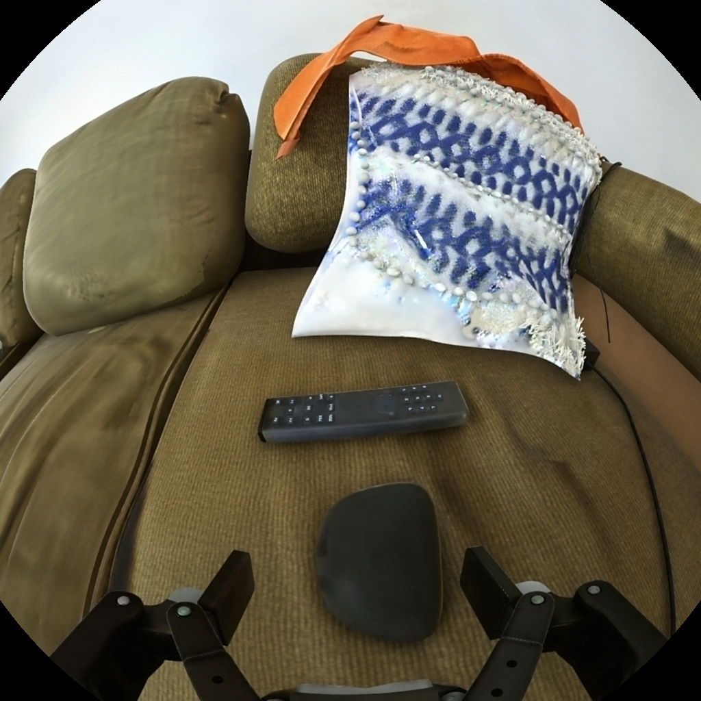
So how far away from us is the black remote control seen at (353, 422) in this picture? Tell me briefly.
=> Roughly 232 millimetres from the viewpoint.
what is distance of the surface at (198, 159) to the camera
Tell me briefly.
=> Approximately 355 millimetres.
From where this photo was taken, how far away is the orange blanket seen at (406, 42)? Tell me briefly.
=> Somewhere near 236 millimetres.
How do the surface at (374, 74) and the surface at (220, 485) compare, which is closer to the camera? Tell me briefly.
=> I'd say the surface at (220, 485).
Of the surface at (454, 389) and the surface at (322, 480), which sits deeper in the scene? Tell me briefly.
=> The surface at (454, 389), by depth.
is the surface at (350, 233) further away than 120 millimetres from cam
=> Yes.
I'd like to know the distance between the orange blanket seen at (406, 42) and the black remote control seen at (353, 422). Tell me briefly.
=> I get 473 millimetres.
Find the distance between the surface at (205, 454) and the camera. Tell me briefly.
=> The surface at (205, 454) sits about 238 millimetres away.
